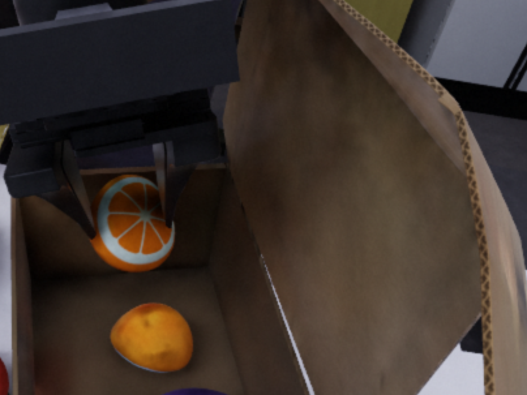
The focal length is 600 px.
A gripper closing on the orange toy food near (162, 335) needs an opening of about 5.6 centimetres.
From the lens, the orange toy food near (162, 335) is about 41.1 centimetres away.
